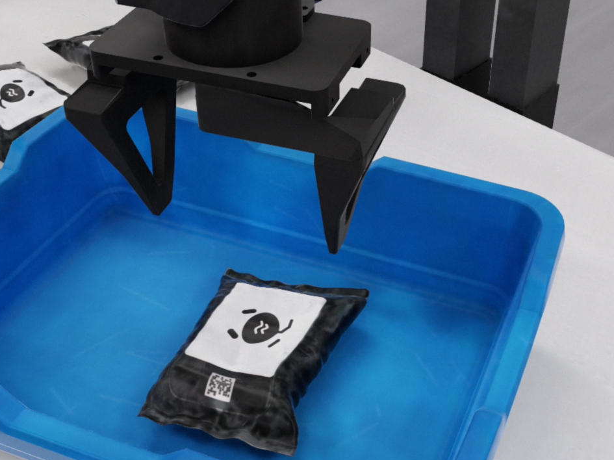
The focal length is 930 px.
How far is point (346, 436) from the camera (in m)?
0.47
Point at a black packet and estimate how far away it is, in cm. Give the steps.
Position in the image: (281, 326)
Edges: (194, 325), (311, 382)
Span in the image = √((311 − 194)² + (382 − 325)²) = 130 px
True span ≈ 6.9 cm
Depth = focal length × true span / span in the image = 930 × 6.9 / 130 = 49.4 cm
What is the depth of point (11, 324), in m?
0.52
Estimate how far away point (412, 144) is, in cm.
69.5
